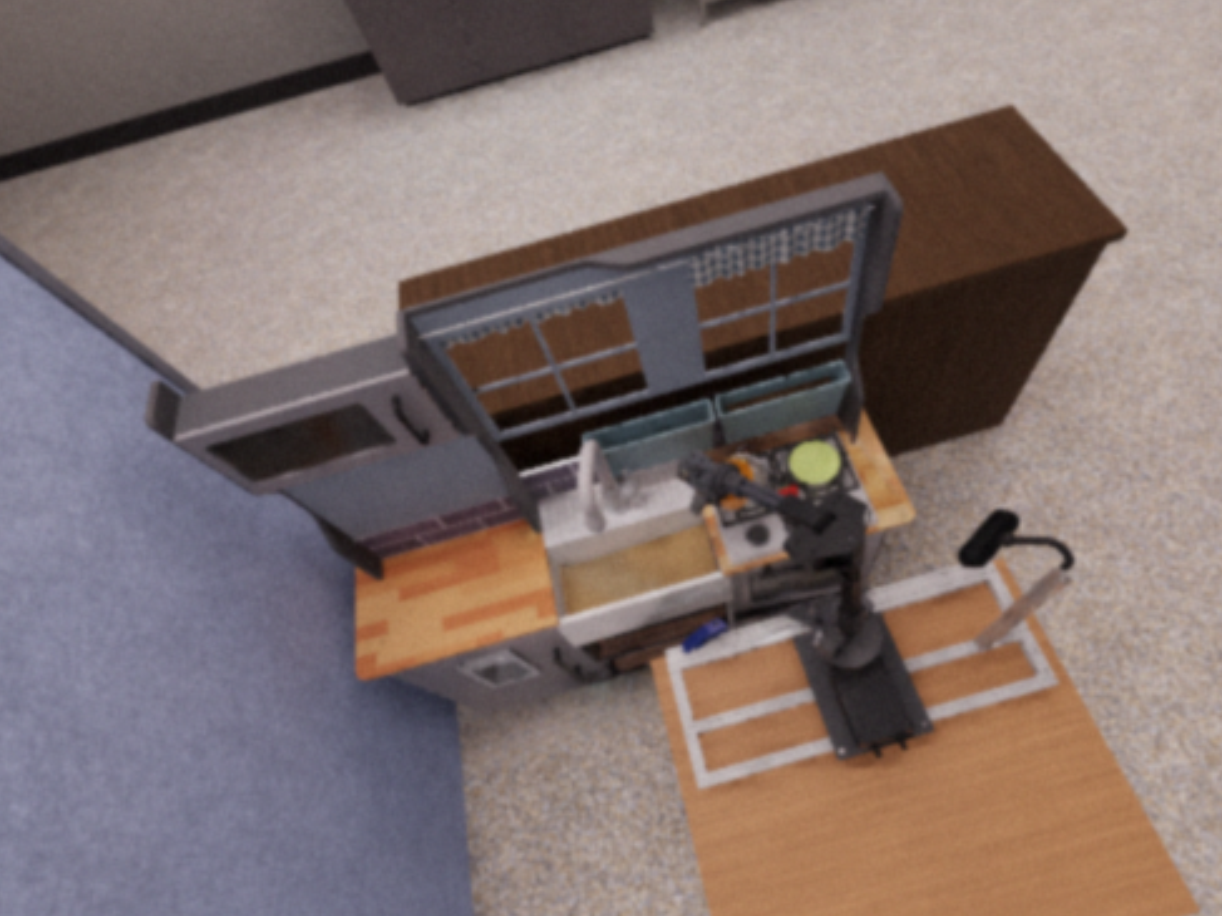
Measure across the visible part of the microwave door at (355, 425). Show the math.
True size ~ 32.3 cm
Opposite edges: (214, 466), (436, 402)
Size in the image = sqrt((436 - 214)**2 + (466 - 402)**2) = 231 px
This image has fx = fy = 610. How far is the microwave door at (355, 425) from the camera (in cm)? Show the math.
Distance = focal length * true size / size in the image = 610 * 32.3 / 231 = 85.3 cm
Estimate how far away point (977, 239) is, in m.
1.240
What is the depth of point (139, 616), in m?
0.778
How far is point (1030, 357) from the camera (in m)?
1.533
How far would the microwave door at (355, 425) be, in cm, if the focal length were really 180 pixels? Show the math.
Distance = focal length * true size / size in the image = 180 * 32.3 / 231 = 25.2 cm
